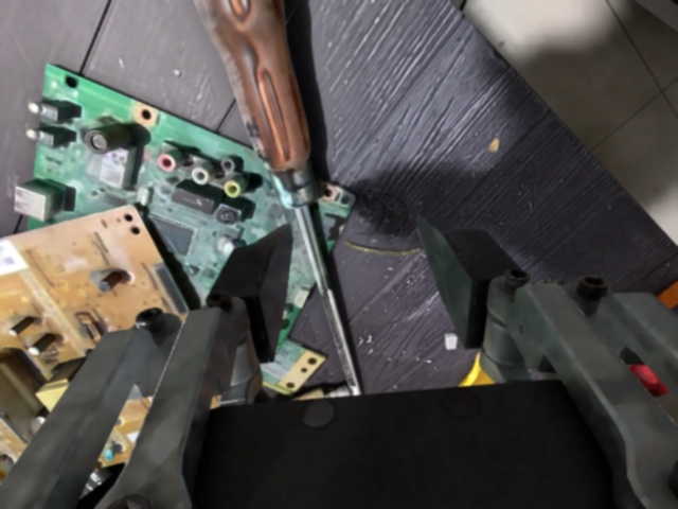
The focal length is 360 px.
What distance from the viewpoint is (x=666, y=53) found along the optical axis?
0.496 m

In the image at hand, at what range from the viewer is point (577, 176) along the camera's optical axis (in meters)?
0.188

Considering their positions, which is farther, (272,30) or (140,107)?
(140,107)

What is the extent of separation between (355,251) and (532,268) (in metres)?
0.106

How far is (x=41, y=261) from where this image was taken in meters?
0.189

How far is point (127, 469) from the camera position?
3.8 cm

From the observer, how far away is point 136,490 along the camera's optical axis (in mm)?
36

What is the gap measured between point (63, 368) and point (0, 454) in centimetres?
10.6

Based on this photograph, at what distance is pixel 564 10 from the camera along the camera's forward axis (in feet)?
1.543

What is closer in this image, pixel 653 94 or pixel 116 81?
pixel 116 81

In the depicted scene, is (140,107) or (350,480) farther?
(140,107)

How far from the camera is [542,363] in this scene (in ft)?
0.188

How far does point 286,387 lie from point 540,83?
1.747 ft

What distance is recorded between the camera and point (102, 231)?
0.603 ft

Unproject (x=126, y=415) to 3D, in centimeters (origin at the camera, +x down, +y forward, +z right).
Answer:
(10.4, 23.4, -13.8)

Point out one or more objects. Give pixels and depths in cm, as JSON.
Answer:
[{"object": "long screwdriver", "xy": [252, 46], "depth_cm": 13.1}]

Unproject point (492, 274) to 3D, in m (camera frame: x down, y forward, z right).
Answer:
(0.004, 0.083, 0.035)

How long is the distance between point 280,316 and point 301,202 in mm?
77
